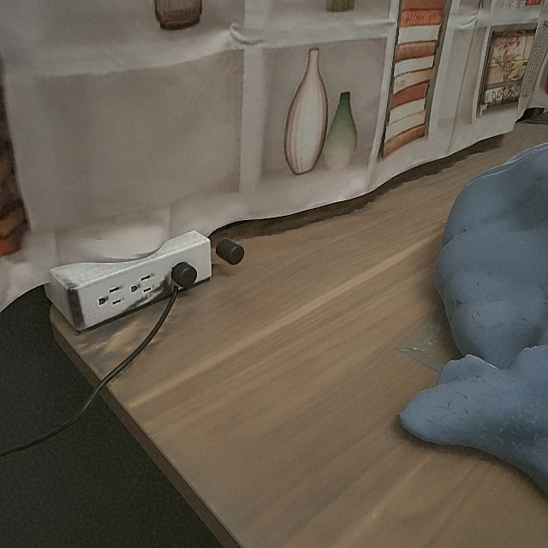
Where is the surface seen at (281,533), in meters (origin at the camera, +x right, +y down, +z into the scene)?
(0.004, 0.151, 0.279)

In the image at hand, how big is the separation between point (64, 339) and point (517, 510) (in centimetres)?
36.2

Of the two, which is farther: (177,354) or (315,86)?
(315,86)

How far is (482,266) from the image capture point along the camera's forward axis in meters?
0.43

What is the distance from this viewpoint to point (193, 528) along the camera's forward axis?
0.94 metres

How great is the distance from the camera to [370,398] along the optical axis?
1.216ft

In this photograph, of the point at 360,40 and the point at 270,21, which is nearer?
the point at 270,21

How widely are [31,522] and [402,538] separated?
52.6 centimetres

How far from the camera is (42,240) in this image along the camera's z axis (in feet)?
1.29

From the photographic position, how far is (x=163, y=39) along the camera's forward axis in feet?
1.16

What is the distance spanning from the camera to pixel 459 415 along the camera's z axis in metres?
0.32

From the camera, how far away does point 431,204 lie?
68.9 centimetres

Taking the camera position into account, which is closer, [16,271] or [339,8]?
[16,271]

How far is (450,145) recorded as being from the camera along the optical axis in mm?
753

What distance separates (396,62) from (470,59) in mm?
225

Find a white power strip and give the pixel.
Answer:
(139, 279)

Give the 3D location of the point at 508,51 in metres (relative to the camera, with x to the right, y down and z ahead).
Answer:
(0.399, -0.378, 0.818)

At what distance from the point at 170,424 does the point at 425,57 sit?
0.56 metres
